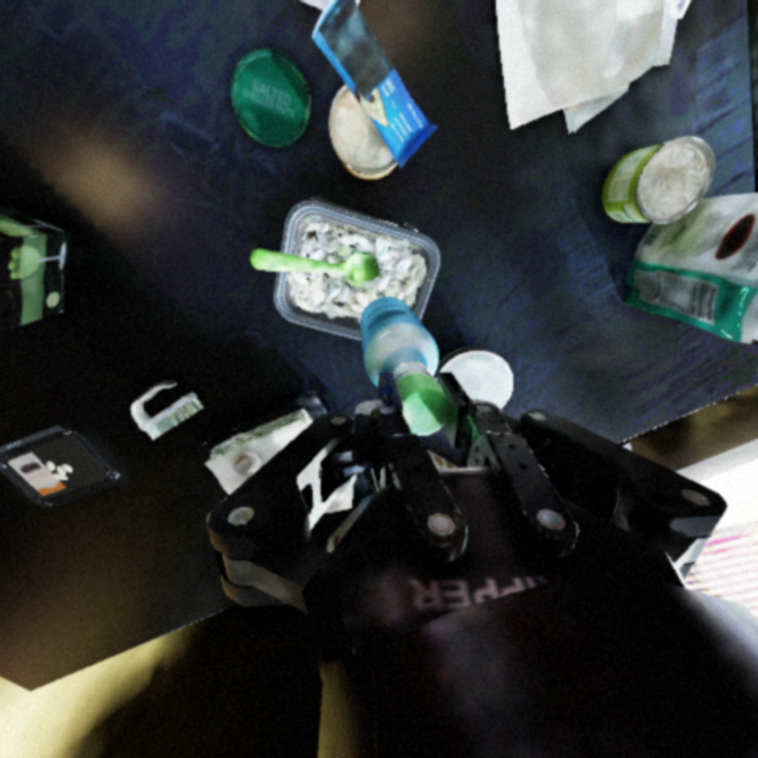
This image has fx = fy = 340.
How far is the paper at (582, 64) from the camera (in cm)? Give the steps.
Physical size: about 15.8 cm
Endpoints: (502, 64), (653, 64)
Apparent size = 653 - 502 = 151 px
Distance = focal length * physical size / apparent size = 340 * 15.8 / 151 = 35.6 cm
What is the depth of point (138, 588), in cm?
72.9
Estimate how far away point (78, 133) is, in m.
0.391
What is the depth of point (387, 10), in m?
0.358
